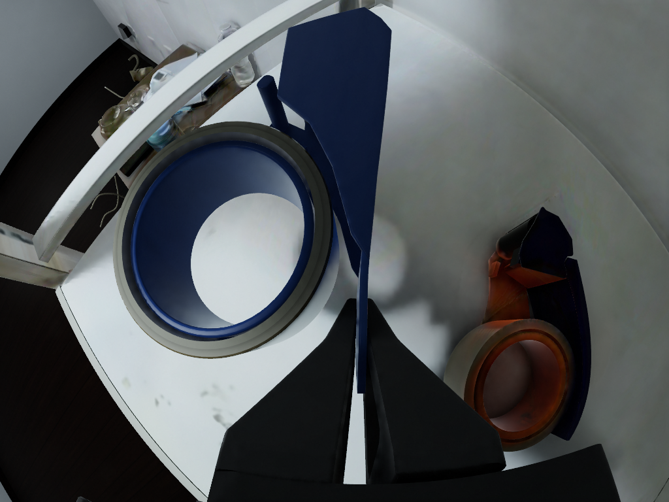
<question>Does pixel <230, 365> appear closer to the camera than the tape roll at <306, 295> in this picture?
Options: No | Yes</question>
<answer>No</answer>
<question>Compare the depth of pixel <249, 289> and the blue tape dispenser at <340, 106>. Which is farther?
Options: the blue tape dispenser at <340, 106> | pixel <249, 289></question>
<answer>pixel <249, 289></answer>
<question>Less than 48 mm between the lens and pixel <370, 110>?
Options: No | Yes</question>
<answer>No</answer>
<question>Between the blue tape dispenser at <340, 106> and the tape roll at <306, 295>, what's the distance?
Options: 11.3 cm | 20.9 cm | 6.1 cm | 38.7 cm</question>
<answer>6.1 cm</answer>
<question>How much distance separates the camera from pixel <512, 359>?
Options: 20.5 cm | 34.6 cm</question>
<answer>20.5 cm</answer>
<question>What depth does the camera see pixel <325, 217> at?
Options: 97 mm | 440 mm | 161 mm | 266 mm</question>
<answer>97 mm</answer>
